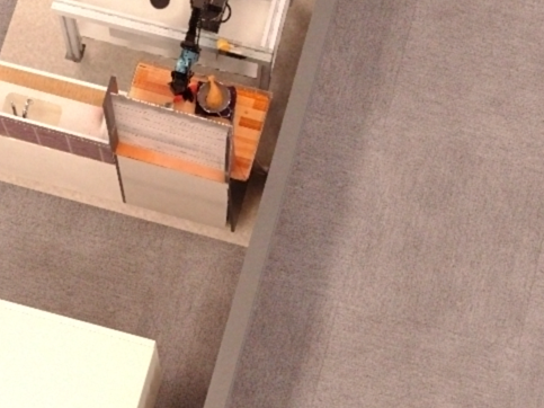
Q1. how far past the silver metal container seen at (x=201, y=97) is point (x=354, y=96), depth-wise
A rough figure will do.
A1. Around 2 ft.

Q2. Which one is more distant from the lens: point (x=146, y=133) or point (x=386, y=259)?
A2. Point (x=386, y=259).

Q3. How far off is the silver metal container seen at (x=201, y=97) from point (x=354, y=96)? A rough figure will do.
A3. Around 3 ft.

Q4. what is distance between point (x=386, y=259) and point (x=12, y=142)
A rough figure will do.
A4. Around 4 ft.

Q5. Estimate depth: point (x=216, y=259). A rough figure will do.
A5. Around 15 ft.

Q6. Report the depth value at point (x=11, y=222). A rough figure will do.
A6. Around 15 ft.

Q7. Please tell me the depth of point (x=42, y=80) as seen from the camera. A rough figure will do.
A7. Around 14 ft.

